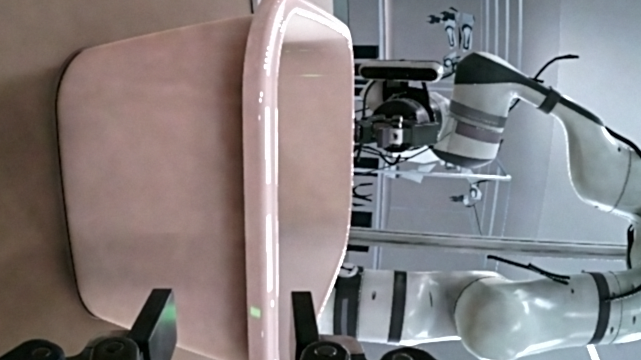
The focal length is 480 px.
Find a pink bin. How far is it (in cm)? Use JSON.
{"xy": [174, 119], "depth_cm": 23.5}
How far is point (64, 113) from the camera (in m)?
0.266
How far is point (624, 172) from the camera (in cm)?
56.3
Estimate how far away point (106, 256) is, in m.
0.276
